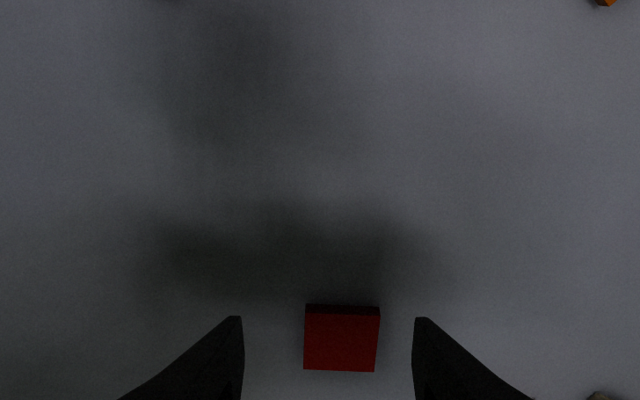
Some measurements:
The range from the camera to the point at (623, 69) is 130 mm.
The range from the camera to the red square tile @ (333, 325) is 162 mm.
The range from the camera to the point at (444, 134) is 139 mm.
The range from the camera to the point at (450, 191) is 146 mm.
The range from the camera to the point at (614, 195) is 146 mm.
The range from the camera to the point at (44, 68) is 132 mm.
